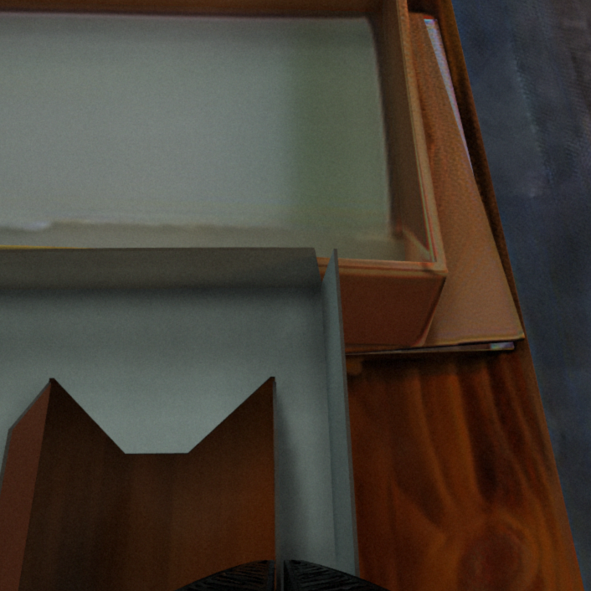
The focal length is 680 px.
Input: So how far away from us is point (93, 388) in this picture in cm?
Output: approx. 25.1 cm
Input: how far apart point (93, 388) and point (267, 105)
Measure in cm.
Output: approx. 24.3 cm
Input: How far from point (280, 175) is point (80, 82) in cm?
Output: approx. 14.7 cm
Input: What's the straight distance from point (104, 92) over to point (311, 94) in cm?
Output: approx. 13.1 cm
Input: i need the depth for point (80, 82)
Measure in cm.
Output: approx. 43.2 cm
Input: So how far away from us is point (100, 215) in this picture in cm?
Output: approx. 38.0 cm
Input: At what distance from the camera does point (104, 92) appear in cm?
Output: approx. 42.9 cm
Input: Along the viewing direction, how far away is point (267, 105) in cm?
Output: approx. 42.9 cm
